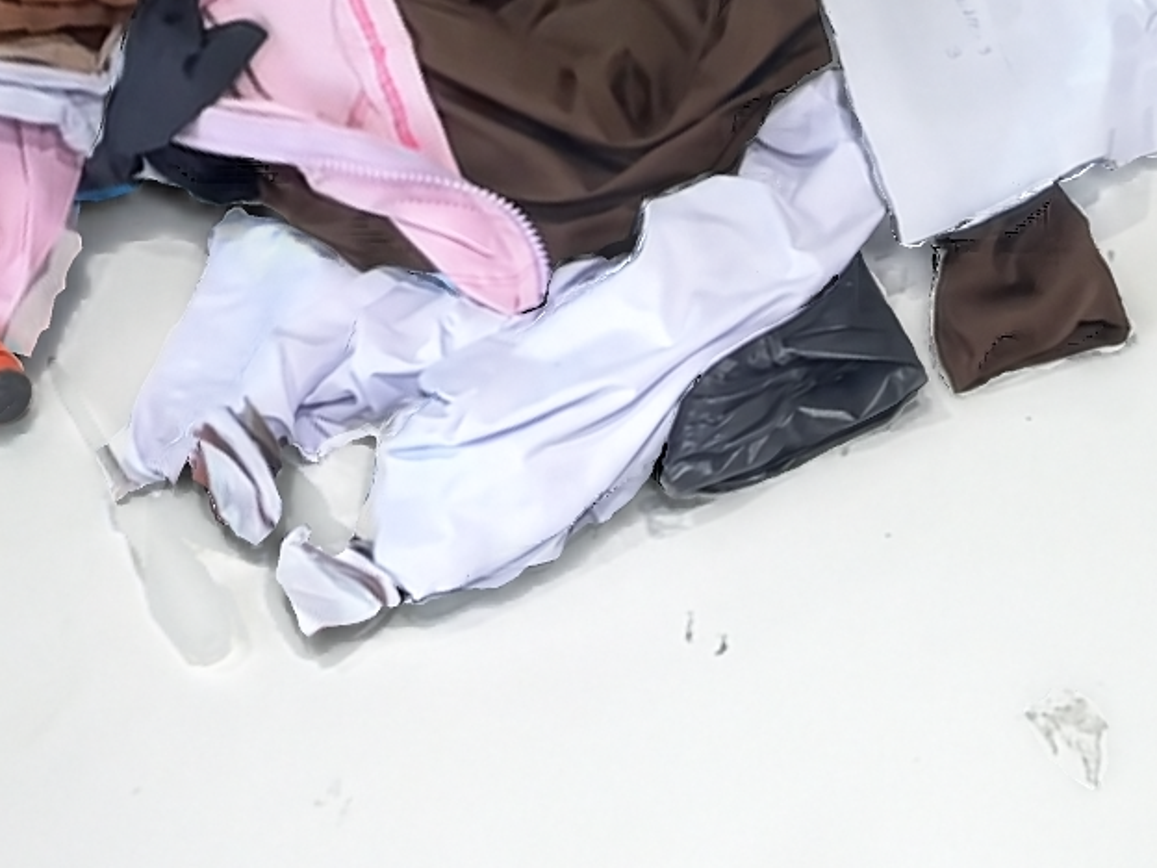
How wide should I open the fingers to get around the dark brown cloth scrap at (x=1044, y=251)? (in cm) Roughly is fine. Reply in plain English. Roughly 8 cm.
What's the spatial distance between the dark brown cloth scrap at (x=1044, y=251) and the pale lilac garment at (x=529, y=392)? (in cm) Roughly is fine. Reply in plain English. Somewhere around 22 cm.
